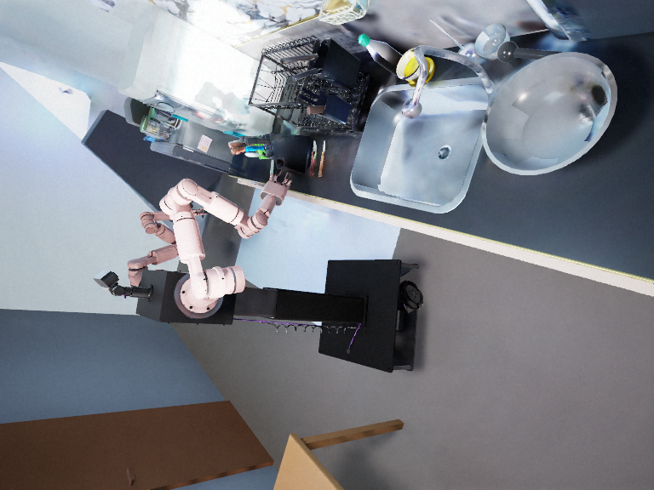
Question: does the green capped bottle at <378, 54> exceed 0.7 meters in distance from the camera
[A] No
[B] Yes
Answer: [B]

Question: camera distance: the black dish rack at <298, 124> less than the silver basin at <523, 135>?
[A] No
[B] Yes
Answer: [A]

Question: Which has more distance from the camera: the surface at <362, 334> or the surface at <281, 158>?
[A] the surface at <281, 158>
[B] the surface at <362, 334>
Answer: [B]

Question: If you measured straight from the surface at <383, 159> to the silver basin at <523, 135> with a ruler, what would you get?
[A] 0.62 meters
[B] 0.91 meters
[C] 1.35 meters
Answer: [A]

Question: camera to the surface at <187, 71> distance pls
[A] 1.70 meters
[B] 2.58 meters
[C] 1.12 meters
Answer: [A]

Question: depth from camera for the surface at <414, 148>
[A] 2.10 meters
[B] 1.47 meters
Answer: [B]

